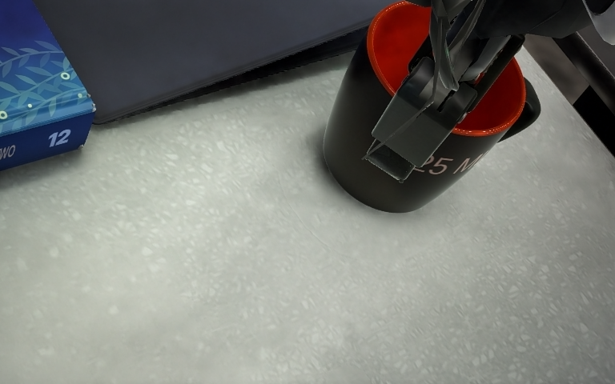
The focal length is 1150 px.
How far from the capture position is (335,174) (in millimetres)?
625

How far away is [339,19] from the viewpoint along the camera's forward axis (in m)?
0.67

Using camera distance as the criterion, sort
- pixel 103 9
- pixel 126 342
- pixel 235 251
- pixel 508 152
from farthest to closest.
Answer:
pixel 508 152
pixel 103 9
pixel 235 251
pixel 126 342

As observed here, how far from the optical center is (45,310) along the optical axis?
0.52 meters

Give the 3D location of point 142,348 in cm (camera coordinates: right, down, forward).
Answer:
(-7.6, 7.2, 52.8)

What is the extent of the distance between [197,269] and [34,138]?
0.329 ft

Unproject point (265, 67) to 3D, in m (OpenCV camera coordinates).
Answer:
(-0.024, -0.071, 0.653)

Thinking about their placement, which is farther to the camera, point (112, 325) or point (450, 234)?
point (450, 234)

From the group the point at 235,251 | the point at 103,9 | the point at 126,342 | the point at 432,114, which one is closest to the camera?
the point at 432,114

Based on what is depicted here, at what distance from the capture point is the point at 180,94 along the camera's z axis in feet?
2.00

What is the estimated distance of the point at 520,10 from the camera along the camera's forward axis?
442 mm

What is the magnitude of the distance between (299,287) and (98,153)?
122 millimetres

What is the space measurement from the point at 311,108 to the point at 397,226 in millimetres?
85

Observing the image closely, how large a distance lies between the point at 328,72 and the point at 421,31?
75 mm

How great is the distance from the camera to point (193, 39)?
0.63 metres

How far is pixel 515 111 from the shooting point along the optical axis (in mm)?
583

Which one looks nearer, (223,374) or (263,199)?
(223,374)

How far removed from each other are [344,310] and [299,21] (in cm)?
17.6

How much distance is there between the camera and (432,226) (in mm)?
635

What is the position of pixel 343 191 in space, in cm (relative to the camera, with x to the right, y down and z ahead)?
(1.9, 0.0, 62.6)

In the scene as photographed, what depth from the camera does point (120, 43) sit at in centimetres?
61.6

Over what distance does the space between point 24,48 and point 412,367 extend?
24.7 centimetres

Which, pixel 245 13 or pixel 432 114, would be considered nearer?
pixel 432 114
